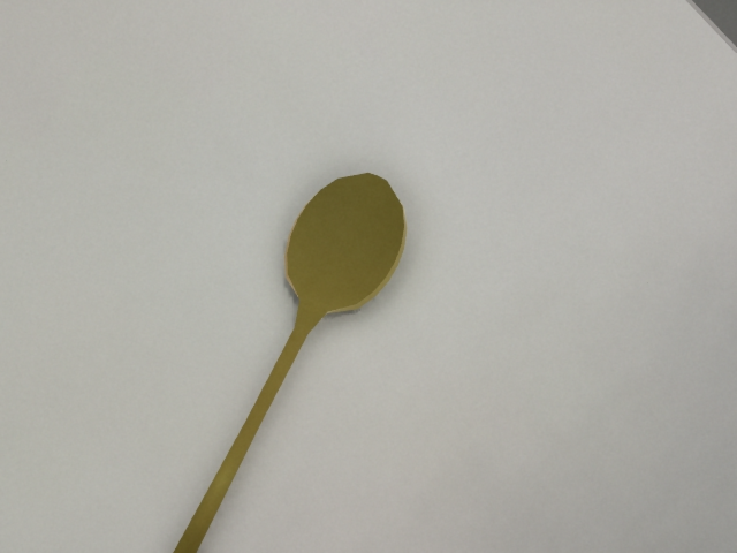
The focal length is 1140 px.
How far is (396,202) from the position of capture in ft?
0.81

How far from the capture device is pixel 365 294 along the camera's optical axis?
240mm

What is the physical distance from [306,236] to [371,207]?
0.051 ft

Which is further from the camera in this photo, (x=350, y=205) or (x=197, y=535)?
(x=350, y=205)

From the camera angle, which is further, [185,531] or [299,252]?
[299,252]

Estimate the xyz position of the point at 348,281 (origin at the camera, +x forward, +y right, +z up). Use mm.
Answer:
(243, -4, -1)

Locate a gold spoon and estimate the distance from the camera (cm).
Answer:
(352, 267), 24.5 cm

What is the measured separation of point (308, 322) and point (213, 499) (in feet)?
0.14

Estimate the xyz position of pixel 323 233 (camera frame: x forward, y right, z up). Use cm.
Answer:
(24.7, -1.0, 0.9)

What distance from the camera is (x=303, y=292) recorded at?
0.24 m

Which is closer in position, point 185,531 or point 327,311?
point 185,531

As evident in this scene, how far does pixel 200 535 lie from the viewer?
21.8 centimetres

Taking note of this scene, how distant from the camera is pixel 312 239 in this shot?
0.806 ft

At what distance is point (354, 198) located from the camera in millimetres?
248

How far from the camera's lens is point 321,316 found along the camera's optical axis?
0.24 meters

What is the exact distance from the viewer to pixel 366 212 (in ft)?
0.81
